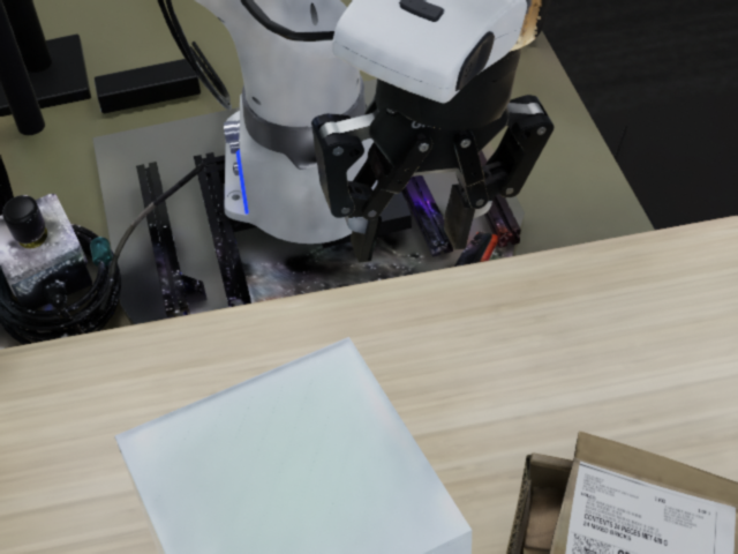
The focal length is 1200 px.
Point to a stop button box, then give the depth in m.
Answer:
(32, 264), 1.149 m

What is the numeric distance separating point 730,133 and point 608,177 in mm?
1303

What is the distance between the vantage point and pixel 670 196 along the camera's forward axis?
7.866 ft

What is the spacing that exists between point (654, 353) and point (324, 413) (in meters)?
0.340

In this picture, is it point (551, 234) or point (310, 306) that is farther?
point (551, 234)

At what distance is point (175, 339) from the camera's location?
1006 millimetres

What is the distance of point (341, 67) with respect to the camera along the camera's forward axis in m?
1.081

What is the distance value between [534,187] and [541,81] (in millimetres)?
179

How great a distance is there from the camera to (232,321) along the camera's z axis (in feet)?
3.332

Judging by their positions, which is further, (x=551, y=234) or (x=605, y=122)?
(x=605, y=122)

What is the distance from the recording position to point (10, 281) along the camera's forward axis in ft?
3.761

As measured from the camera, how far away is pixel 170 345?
1.002 metres

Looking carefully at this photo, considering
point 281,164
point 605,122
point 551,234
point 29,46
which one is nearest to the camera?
point 281,164

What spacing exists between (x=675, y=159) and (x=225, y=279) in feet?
4.950

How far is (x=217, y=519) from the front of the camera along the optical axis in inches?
27.76

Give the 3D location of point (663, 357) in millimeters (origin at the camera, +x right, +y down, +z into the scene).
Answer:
(238, 65, 967)

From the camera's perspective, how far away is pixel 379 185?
2.258ft

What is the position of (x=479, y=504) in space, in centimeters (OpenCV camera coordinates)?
(8.2, 16.9, 88.6)
